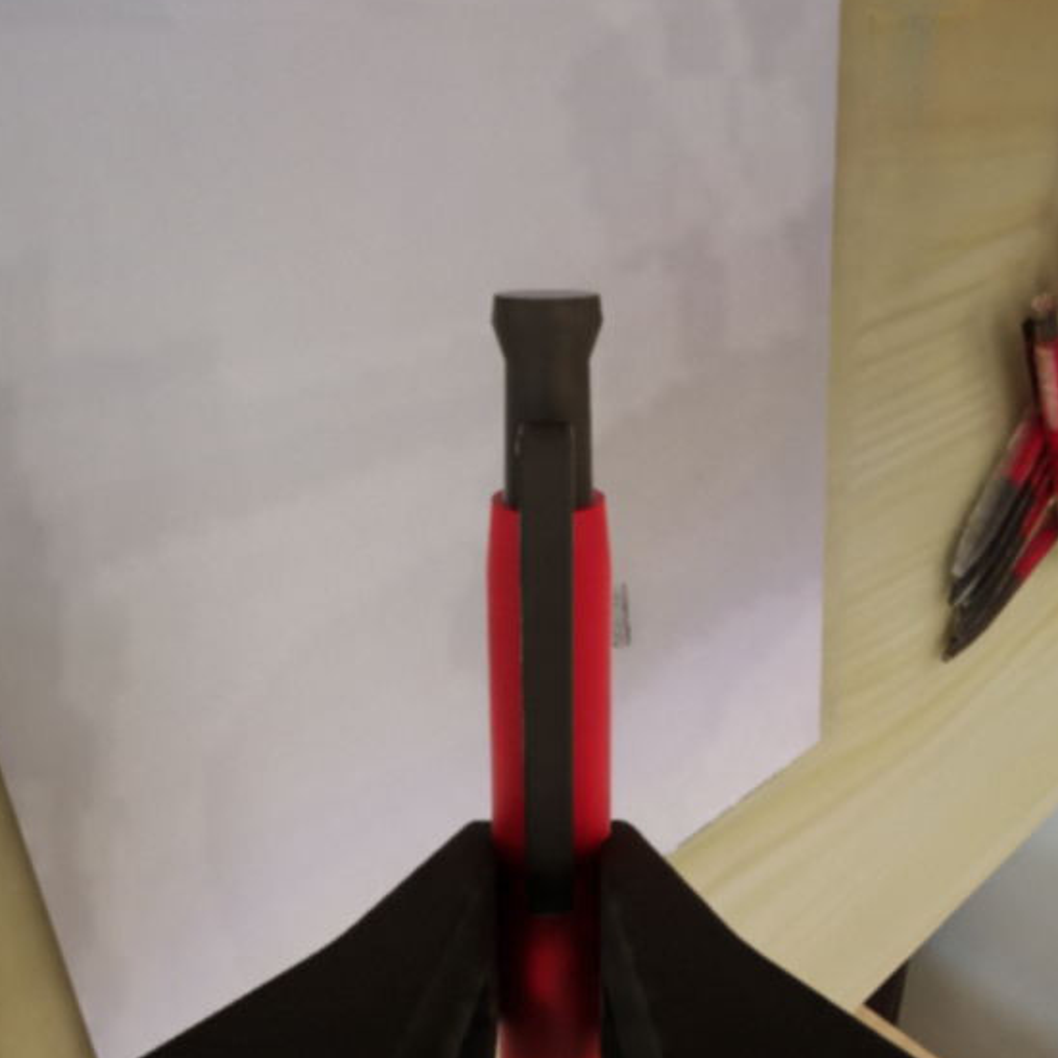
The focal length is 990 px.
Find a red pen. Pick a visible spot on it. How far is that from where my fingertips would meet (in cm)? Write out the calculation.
Where the fingertips would meet: pixel (549, 877), depth ≈ 9.7 cm
Red pen: pixel (538, 1035), depth ≈ 9.0 cm
Forward = object depth - fingertip depth = 9.0 - 9.7 = -0.7 cm
Right of the fingertips ≈ -0.1 cm
Down from the fingertips ≈ 1.2 cm
Straight-line distance = √(forward² + right² + down²) = √((-0.7)² + (-0.1)² + 1.2²) = 1.4 cm
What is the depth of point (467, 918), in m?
0.069
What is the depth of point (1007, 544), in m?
0.363
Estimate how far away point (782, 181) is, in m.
0.232
